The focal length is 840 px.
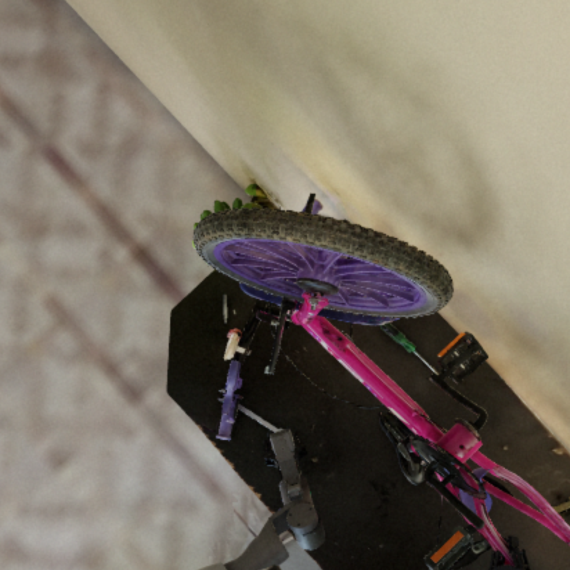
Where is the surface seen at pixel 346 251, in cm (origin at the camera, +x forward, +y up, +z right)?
(111.5, 4.4, 8.0)

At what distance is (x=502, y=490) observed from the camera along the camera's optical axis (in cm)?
162.2

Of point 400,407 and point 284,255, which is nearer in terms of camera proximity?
point 284,255

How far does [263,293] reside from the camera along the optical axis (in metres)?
1.499

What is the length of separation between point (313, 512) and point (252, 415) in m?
0.322

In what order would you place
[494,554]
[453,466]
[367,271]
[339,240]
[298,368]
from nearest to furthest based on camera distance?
1. [339,240]
2. [367,271]
3. [453,466]
4. [494,554]
5. [298,368]

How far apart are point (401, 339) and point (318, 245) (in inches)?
29.45

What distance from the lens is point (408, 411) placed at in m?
1.531

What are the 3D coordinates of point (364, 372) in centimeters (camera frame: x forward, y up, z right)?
(157.1, -16.4, 14.9)

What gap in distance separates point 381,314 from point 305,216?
0.362 m

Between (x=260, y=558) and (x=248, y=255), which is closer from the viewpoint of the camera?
(x=248, y=255)

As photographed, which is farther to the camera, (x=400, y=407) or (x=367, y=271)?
(x=400, y=407)

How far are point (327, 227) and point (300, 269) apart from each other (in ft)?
0.589

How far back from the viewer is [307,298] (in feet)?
4.246

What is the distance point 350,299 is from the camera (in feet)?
4.696

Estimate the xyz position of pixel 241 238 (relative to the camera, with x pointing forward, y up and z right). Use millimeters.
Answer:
(1188, 64, -61)

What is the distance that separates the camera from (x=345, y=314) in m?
1.498

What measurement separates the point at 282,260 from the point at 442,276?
0.248 meters

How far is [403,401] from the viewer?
5.043 ft

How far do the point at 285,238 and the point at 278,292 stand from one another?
13.33 inches

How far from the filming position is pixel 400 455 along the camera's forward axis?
1739 mm

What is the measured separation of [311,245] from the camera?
1.117 m

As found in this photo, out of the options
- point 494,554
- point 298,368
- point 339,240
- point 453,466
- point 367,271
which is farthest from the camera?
point 298,368
